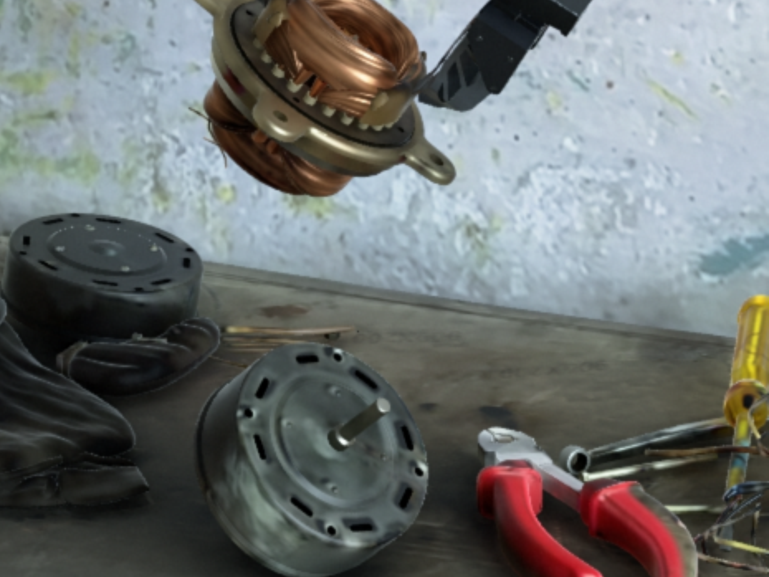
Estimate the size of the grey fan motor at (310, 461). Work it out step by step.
Physical size ≈ 9.0 cm
Edge pixels: (246, 370), (375, 553)
Size in the image = √((375 - 246)² + (553 - 370)²) = 224 px
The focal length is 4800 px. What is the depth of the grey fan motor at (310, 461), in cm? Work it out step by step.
Depth = focal length × physical size / size in the image = 4800 × 9.0 / 224 = 192.9 cm
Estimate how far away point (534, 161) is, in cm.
220.8
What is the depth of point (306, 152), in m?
1.997
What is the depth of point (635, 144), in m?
2.186
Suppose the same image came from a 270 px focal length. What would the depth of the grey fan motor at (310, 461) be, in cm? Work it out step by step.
Depth = focal length × physical size / size in the image = 270 × 9.0 / 224 = 10.8 cm
